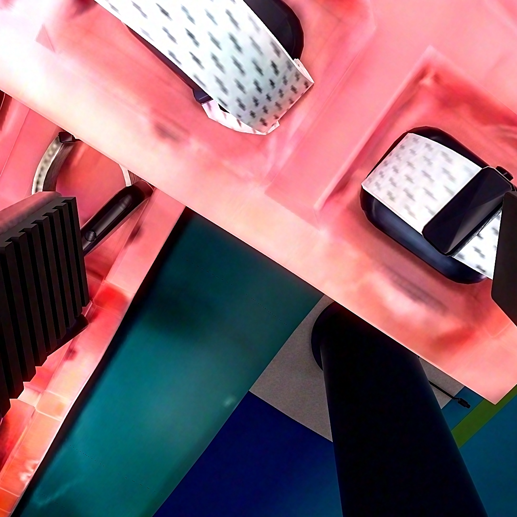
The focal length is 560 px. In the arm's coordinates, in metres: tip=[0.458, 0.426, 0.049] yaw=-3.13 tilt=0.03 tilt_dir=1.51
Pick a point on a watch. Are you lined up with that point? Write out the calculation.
Watch: at (412, 210)
Where the gripper would land: (283, 169)
Gap right in the picture ≈ 0.031 m
Gap up in the picture ≈ -0.004 m
Picture right, in the arm's axes = (cos(yaw), sin(yaw)) = (cos(-3.13), sin(-3.13)) = (-1.000, -0.012)
Picture up, in the arm's axes = (-sin(yaw), cos(yaw)) = (0.012, -1.000)
Move = gap right × picture right + gap up × picture up = 0.031 × (-1.000, -0.012) + (-0.004) × (0.012, -1.000) = (-0.031, 0.004) m
New position = tip + move = (0.458, 0.426) + (-0.031, 0.004) = (0.427, 0.430) m
Length of the move = √((-0.031)² + 0.004²) = 0.031 m
Lined up (within 0.02 m)? 0.031 ≥ 0.02, so no
